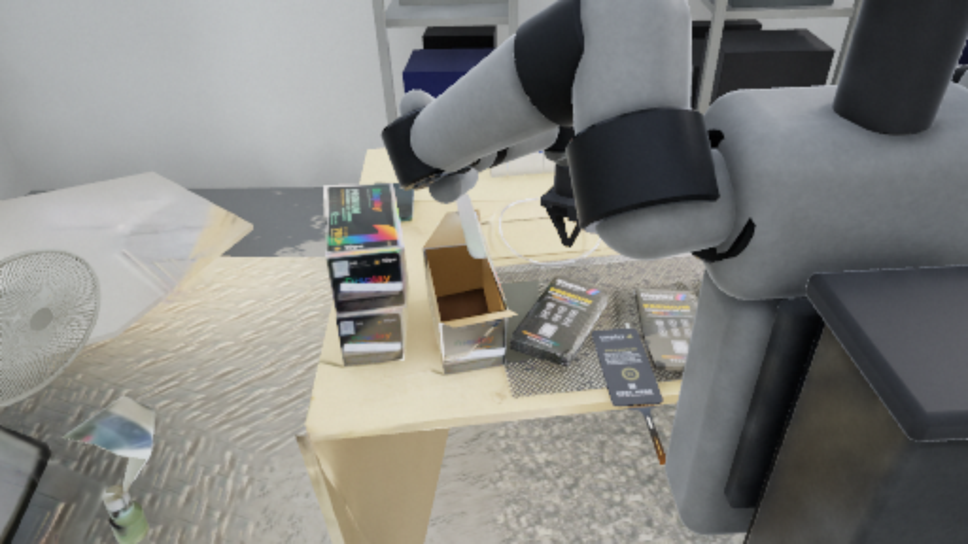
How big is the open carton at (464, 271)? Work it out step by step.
Actual size ≈ 26.4 cm
Opposite edges: (451, 211), (485, 368)
Size in pixels = √((485 − 451)² + (368 − 211)²) = 161 px
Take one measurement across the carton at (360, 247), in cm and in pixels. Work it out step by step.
Actual size ≈ 10.5 cm
Opposite edges: (325, 250), (404, 245)
Size in pixels = √((404 − 325)² + (250 − 245)²) = 79 px
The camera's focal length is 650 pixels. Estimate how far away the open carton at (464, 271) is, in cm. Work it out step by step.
Depth = focal length × actual size / size in pixels = 650 × 26.4 / 161 = 106.6 cm
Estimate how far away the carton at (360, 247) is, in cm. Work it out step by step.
Depth = focal length × actual size / size in pixels = 650 × 10.5 / 79 = 86.4 cm
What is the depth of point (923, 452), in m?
0.342
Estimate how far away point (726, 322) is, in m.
0.489
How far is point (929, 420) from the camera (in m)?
0.324
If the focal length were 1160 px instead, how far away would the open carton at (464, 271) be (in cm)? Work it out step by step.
Depth = focal length × actual size / size in pixels = 1160 × 26.4 / 161 = 190.2 cm
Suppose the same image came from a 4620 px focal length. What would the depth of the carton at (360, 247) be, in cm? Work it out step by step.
Depth = focal length × actual size / size in pixels = 4620 × 10.5 / 79 = 614.1 cm
